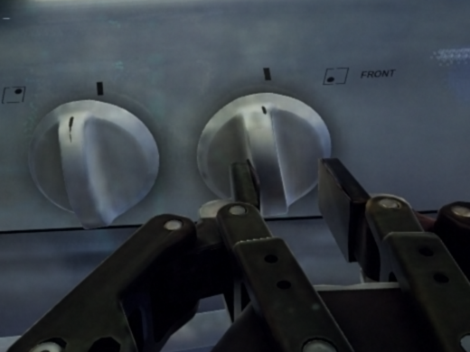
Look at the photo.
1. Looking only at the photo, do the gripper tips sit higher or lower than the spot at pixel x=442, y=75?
Lower
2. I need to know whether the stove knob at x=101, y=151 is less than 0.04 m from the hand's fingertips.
Nope
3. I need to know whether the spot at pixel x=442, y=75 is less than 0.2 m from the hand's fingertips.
Yep
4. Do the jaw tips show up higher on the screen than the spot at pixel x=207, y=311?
Yep
